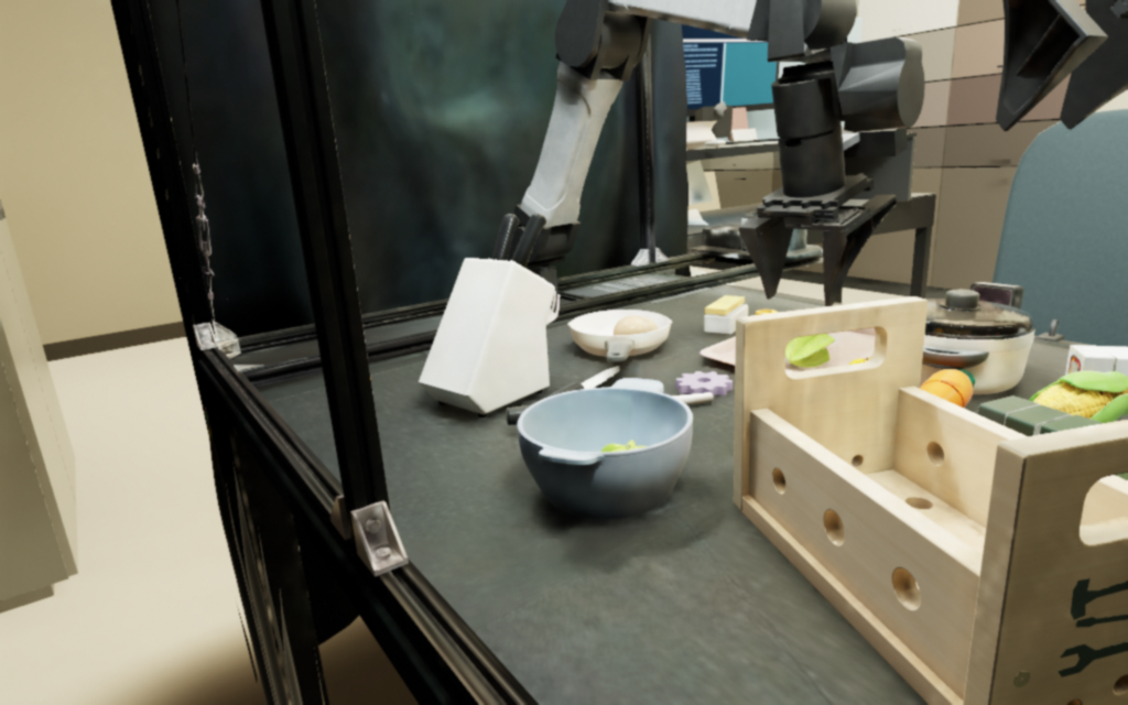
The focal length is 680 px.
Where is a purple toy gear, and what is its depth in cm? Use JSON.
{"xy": [705, 382], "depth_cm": 65.7}
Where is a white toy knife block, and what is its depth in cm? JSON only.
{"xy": [503, 338], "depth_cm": 62.8}
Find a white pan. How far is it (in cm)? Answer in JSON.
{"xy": [584, 335], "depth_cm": 77.1}
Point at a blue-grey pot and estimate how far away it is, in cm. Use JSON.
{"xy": [635, 478], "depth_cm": 42.2}
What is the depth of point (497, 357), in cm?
62.5
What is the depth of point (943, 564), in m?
0.274
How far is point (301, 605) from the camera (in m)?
0.955
